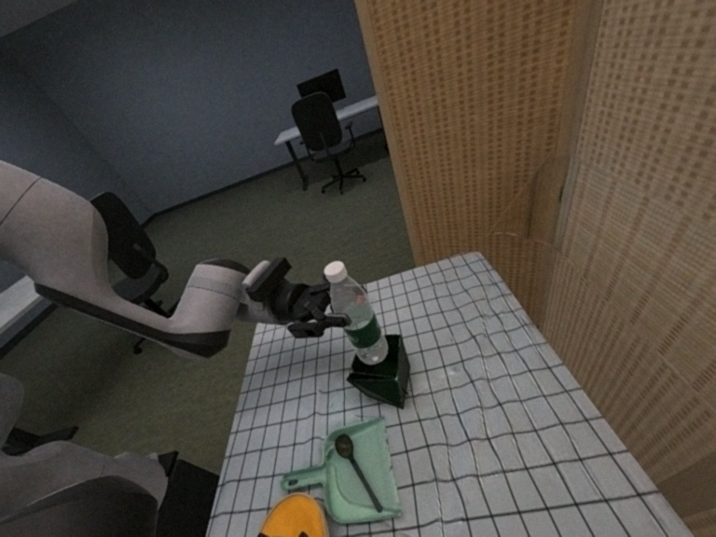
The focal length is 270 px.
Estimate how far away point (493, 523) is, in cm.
38.7
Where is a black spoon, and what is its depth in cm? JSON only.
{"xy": [343, 439], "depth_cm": 52.6}
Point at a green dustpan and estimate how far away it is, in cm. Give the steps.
Location: (367, 453)
Edges: (280, 487), (392, 466)
Span in the image = sqrt((392 - 280)**2 + (487 - 466)**2) = 114 px
Physical span ~ 20.5 cm
Distance = focal length * physical span / span in the image = 270 * 20.5 / 114 = 48.6 cm
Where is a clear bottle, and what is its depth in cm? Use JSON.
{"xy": [373, 341], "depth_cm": 45.8}
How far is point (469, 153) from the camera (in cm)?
82.3
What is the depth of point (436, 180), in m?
0.920
